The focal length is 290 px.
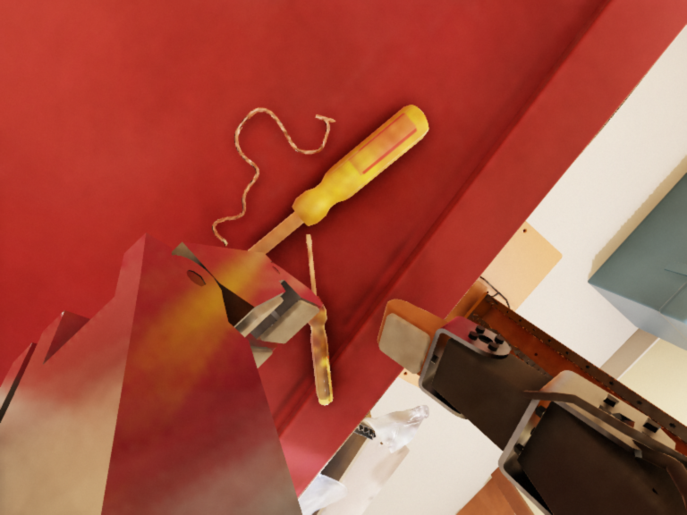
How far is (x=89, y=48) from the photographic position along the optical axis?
5.43 inches

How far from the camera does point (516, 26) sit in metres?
0.166

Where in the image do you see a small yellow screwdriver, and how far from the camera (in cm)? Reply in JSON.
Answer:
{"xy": [321, 380], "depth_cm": 19.7}

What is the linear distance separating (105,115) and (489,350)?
0.216 metres

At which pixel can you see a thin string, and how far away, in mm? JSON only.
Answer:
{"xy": [274, 117], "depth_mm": 158}

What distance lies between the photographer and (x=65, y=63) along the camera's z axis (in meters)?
0.138

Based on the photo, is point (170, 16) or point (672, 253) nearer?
point (170, 16)

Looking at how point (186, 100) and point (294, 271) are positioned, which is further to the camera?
point (294, 271)

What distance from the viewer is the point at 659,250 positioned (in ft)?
3.668

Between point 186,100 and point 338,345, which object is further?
point 338,345

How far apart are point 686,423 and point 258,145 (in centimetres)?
190.1

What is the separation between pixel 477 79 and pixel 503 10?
0.036 meters

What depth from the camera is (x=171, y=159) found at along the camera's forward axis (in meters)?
0.158

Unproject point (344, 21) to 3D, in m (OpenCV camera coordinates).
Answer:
(0.001, -0.125, 0.152)

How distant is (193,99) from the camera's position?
0.151 m

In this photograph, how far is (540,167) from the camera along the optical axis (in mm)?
185

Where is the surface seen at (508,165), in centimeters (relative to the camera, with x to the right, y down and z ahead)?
(10.5, -5.8, 18.1)

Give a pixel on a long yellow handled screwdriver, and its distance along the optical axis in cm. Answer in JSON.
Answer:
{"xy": [403, 134], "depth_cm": 15.4}

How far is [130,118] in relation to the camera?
149 millimetres

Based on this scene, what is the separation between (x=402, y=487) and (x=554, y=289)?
1269 mm
